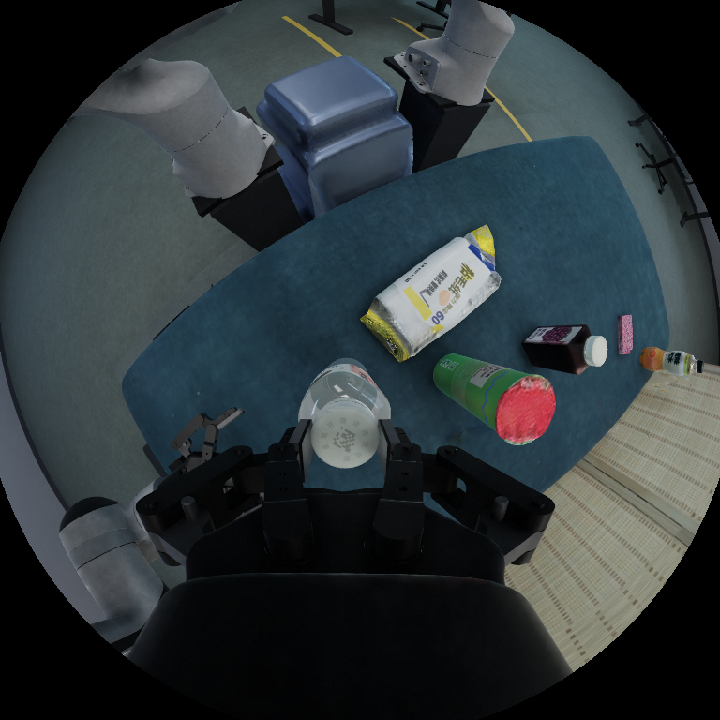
line length the dark purple grape juice bottle at (564, 348) to the orange drink bottle at (653, 363) = 49.3 cm
the dark purple grape juice bottle at (564, 348) depth = 28.2 cm
extra camera distance the orange drink bottle at (653, 363) compared to the green chip can at (472, 383) = 10.0 cm
